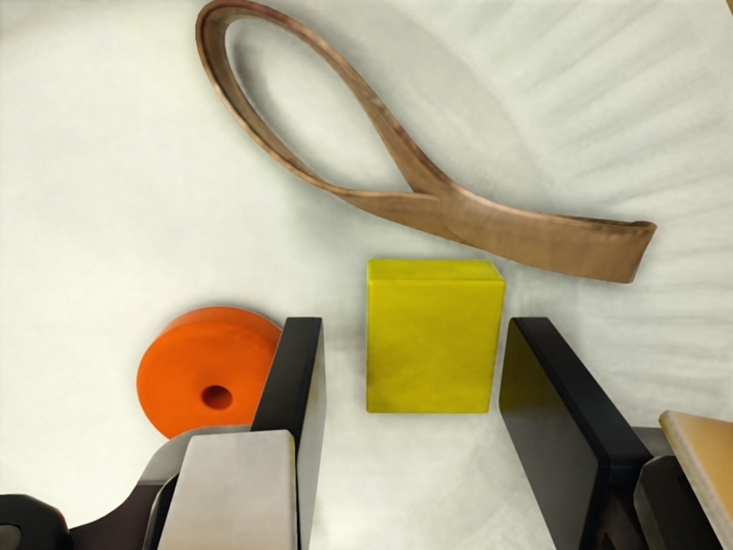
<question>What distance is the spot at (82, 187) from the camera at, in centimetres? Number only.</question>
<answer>9.8</answer>
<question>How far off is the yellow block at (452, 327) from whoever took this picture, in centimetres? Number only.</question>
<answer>9.6</answer>
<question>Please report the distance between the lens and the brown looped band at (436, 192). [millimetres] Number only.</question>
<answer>83</answer>
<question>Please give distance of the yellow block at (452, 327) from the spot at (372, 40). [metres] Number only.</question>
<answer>0.056</answer>
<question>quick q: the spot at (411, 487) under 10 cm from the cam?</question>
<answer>No.</answer>
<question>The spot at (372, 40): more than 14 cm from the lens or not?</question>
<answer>No.</answer>
